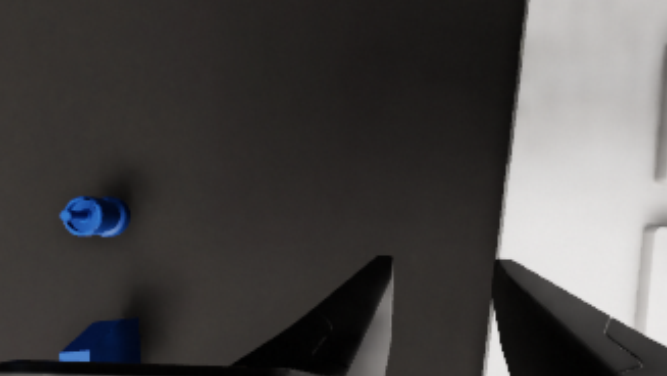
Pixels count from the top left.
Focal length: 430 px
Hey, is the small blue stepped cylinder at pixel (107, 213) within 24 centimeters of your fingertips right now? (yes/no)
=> Yes.
